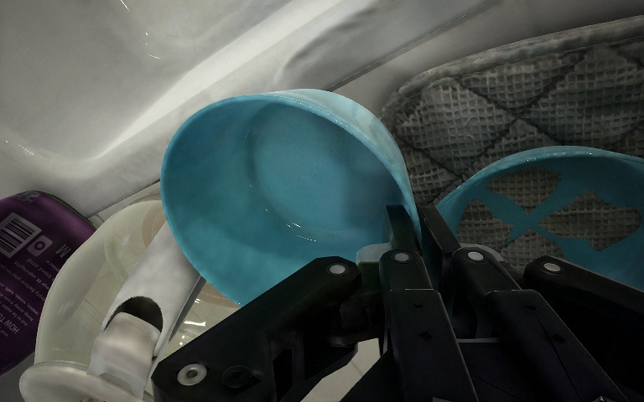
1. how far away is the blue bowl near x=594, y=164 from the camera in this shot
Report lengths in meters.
Its depth is about 0.232m.
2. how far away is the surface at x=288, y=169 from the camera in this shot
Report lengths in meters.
Its depth is about 0.209m.
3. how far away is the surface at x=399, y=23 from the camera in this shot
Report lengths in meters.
Its depth is about 0.224m.
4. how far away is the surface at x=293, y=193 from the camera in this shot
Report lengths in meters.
Its depth is about 0.216m.
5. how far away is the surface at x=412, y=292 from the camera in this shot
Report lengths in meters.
Its depth is about 0.101m.
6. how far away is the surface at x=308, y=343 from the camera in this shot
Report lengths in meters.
Its depth is about 0.125m.
